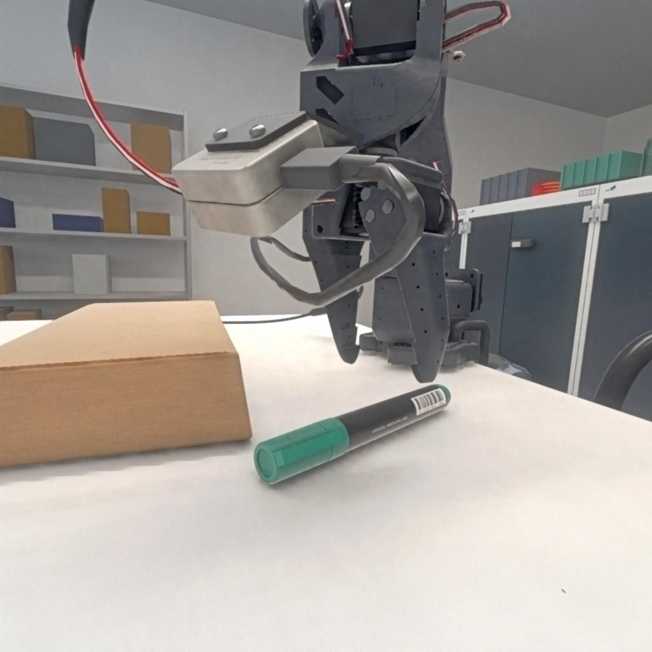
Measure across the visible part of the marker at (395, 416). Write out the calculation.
True size ~ 1.6 cm
Edges: (389, 398), (400, 428)
Apparent size = sqrt((400 - 389)**2 + (428 - 398)**2) = 32 px
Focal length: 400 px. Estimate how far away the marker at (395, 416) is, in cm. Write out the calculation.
Depth = focal length * true size / apparent size = 400 * 1.6 / 32 = 20.0 cm
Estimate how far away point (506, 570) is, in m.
0.12
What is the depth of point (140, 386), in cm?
17.6
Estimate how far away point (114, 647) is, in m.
0.09
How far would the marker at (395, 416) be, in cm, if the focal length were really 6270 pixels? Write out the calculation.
Depth = focal length * true size / apparent size = 6270 * 1.6 / 32 = 313.5 cm
